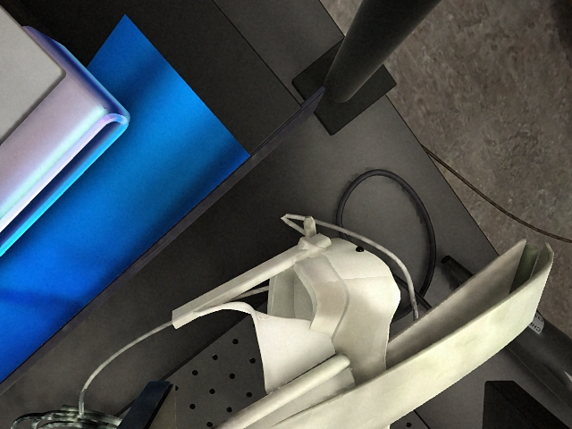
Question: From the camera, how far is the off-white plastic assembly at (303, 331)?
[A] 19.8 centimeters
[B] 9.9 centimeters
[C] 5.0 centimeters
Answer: [A] 19.8 centimeters

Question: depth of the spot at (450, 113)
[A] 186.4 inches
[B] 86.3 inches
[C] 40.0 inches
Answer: [C] 40.0 inches

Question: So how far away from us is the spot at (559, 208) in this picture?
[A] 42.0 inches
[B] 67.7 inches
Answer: [A] 42.0 inches

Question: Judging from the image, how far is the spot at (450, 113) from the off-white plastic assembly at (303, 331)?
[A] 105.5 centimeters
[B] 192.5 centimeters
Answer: [A] 105.5 centimeters

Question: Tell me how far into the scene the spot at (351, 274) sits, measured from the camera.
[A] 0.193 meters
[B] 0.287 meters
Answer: [A] 0.193 meters

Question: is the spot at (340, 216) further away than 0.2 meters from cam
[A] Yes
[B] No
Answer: [A] Yes

